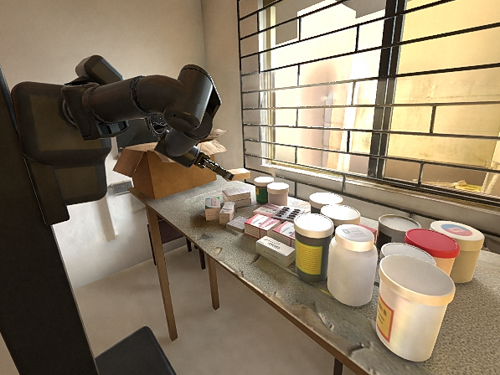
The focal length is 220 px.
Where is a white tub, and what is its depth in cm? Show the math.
Location: (415, 321)
Edge pixels: (389, 349), (424, 260)
Size in the image = √((424 - 389)² + (349 - 260)²) = 96 px
True size ≈ 15.1 cm
Distance = focal length · true size / size in the image = 220 · 15.1 / 96 = 34.6 cm
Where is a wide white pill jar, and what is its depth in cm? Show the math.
Location: (351, 249)
Edge pixels: (349, 305), (355, 225)
Size in the image = √((355 - 349)² + (305 - 225)²) = 80 px
True size ≈ 15.3 cm
Distance = focal length · true size / size in the image = 220 · 15.3 / 80 = 42.1 cm
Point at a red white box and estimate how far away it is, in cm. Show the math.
Location: (262, 225)
Edge pixels: (244, 222), (272, 230)
Size in the image = √((272 - 244)² + (230 - 222)²) = 29 px
True size ≈ 9.0 cm
Distance = focal length · true size / size in the image = 220 · 9.0 / 29 = 68.3 cm
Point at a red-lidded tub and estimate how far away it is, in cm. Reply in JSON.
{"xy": [435, 245], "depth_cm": 43.7}
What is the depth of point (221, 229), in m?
0.744
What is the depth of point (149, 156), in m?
0.962
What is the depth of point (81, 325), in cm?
80.9
